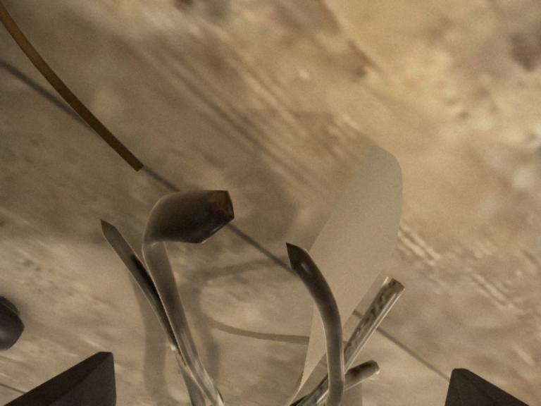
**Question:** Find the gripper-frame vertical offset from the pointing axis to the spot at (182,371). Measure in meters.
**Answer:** 0.032 m down

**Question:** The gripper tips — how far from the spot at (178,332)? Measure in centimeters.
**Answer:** 4.0 cm

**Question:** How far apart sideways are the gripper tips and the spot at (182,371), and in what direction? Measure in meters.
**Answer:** 0.031 m to the left

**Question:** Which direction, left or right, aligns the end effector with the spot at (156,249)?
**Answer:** left

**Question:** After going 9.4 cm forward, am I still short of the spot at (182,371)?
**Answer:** no

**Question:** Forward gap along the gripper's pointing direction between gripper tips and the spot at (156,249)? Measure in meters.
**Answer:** 0.009 m

